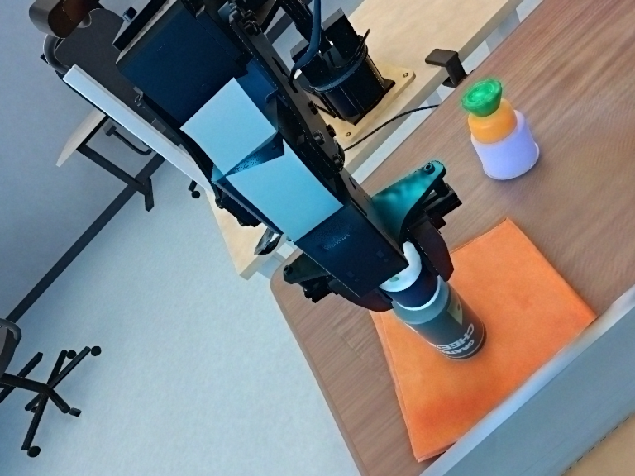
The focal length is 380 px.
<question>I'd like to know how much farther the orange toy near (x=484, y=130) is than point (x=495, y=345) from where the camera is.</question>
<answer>~42 mm.</answer>
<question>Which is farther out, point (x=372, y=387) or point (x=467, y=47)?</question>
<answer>Point (x=467, y=47).</answer>
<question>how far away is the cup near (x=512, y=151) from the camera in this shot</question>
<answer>~329 mm.</answer>
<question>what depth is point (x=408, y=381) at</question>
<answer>~302 mm.</answer>
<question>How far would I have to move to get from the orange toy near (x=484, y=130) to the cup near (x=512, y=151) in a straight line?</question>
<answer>~34 mm.</answer>
